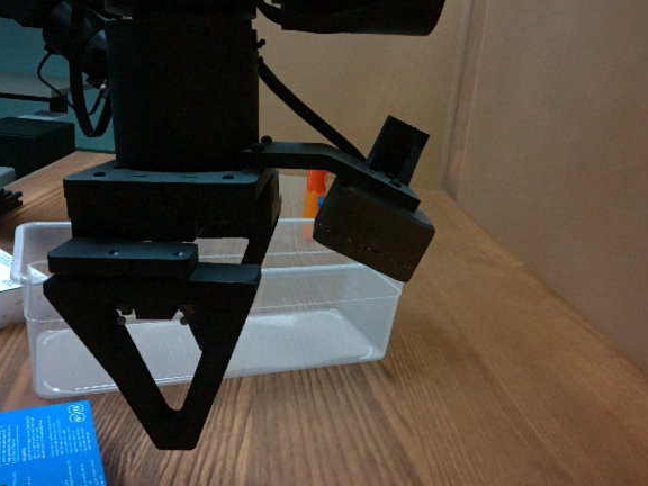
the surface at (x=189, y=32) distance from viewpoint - 210 mm
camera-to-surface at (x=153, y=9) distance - 218 mm
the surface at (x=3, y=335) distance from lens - 517 mm
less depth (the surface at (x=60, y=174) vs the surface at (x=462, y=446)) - The surface at (x=462, y=446)
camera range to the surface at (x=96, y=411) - 430 mm
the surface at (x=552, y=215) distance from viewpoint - 807 mm
